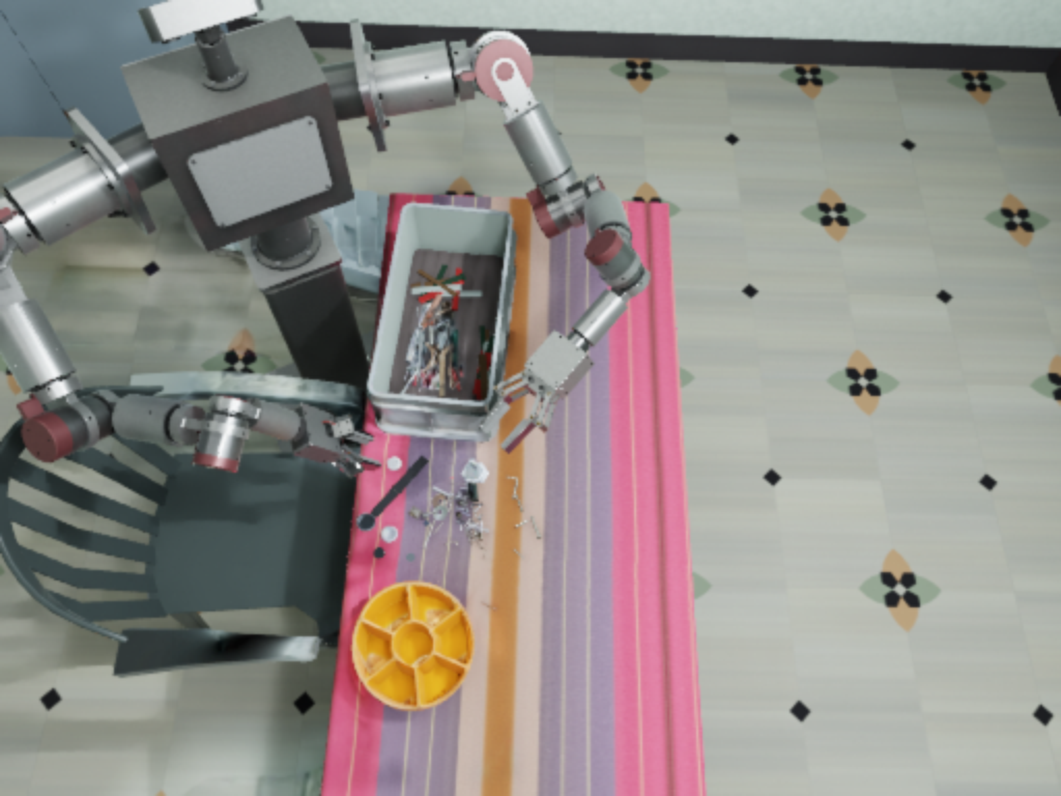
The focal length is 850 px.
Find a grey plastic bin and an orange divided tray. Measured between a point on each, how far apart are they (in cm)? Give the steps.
Grey plastic bin: pixel (459, 266), depth ≈ 181.0 cm
Orange divided tray: pixel (419, 668), depth ≈ 144.1 cm
Difference in the image plane ≈ 74.0 cm
Depth difference = 181.0 − 144.1 = 36.9 cm
Total distance = √(difference in the image plane² + depth difference²) = √(74.0² + 36.9²) = 82.7 cm
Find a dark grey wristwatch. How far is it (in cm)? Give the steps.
Pixel: (396, 490)
Edges: (358, 528), (426, 460)
Span in pixels = √((426 − 358)² + (528 − 460)²) = 96 px
Real span ≈ 18.1 cm
Distance from the camera = focal length × real span ÷ span in pixels = 850 × 18.1 ÷ 96 = 160.3 cm
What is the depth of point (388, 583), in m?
1.549
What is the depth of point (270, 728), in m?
2.036
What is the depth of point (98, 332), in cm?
248.9
